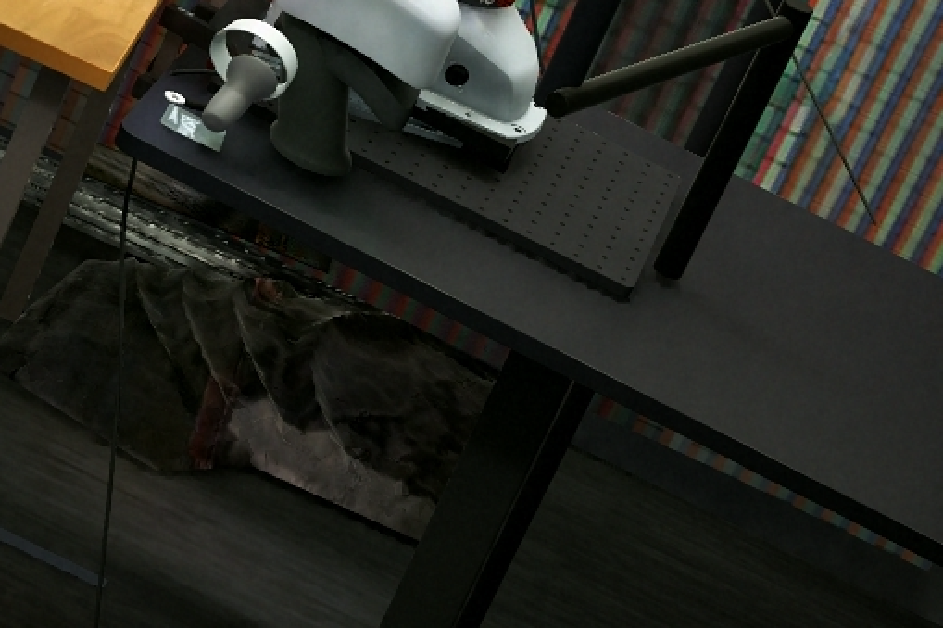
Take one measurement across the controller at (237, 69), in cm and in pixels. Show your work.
True size: about 7.4 cm
Edges: (216, 35), (257, 100)
Size in the image = sqrt((257 - 216)^2 + (100 - 35)^2) = 77 px
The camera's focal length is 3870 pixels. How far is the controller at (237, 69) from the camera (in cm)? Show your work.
Distance = focal length * true size / size in the image = 3870 * 7.4 / 77 = 371.9 cm
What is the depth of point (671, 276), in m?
3.85
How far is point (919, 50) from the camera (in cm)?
490.0
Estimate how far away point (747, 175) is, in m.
5.01
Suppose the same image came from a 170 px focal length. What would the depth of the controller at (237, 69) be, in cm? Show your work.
Distance = focal length * true size / size in the image = 170 * 7.4 / 77 = 16.3 cm
